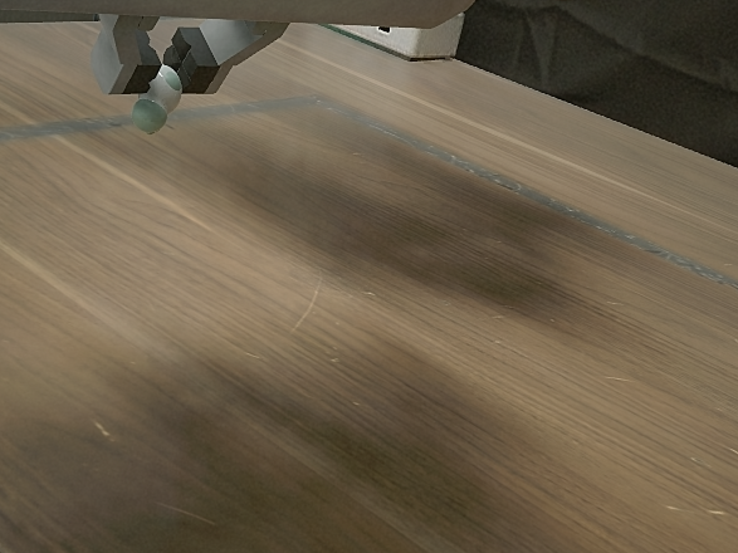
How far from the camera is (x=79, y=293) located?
460 mm

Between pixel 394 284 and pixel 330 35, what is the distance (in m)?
0.550

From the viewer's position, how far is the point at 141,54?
34.3cm

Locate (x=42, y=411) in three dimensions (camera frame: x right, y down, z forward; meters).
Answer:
(-0.118, 0.049, 0.376)

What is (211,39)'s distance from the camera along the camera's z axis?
36.2 cm

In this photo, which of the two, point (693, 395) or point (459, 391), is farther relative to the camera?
point (693, 395)

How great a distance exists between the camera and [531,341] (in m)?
0.507

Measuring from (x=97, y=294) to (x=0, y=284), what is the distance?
4.1 centimetres

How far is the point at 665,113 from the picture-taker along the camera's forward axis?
94.7 centimetres

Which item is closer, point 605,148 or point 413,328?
point 413,328

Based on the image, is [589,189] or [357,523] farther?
[589,189]

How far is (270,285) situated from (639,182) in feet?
1.267

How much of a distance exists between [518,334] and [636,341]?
67mm

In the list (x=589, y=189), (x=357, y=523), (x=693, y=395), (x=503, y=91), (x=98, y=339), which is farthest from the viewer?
(x=503, y=91)

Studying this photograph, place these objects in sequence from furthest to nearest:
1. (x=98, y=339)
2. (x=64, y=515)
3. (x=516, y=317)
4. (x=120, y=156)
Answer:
(x=120, y=156) > (x=516, y=317) > (x=98, y=339) > (x=64, y=515)

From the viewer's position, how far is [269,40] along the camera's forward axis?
14.11 inches

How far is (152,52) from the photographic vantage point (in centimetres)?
34.7

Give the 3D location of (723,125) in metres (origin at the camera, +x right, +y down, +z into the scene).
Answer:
(0.313, -0.134, 0.915)

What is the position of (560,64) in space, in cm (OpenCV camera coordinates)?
(18.7, -20.7, 101.6)

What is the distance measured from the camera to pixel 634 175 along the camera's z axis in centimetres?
80.2

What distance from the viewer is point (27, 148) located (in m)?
0.599

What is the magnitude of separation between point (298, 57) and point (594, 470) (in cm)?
59.6

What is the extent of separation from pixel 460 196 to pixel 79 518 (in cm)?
40.0
